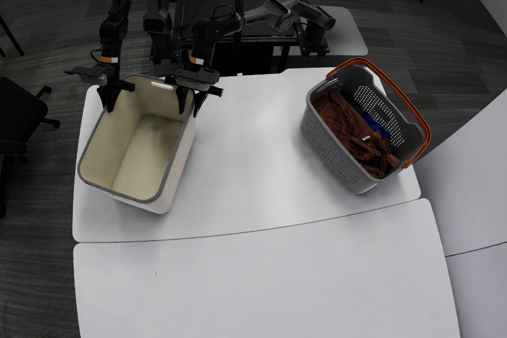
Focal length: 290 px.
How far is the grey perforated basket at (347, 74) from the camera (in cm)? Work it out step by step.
Physical span ≈ 37.7 cm
Edge pixels: (323, 79), (400, 171)
Apparent span = √((400 - 323)² + (171 - 79)²) = 120 px
Depth = focal length × physical span / apparent span = 290 × 37.7 / 120 = 91.1 cm
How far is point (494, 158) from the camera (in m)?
0.71
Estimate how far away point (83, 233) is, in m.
0.75
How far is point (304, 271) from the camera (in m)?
0.80
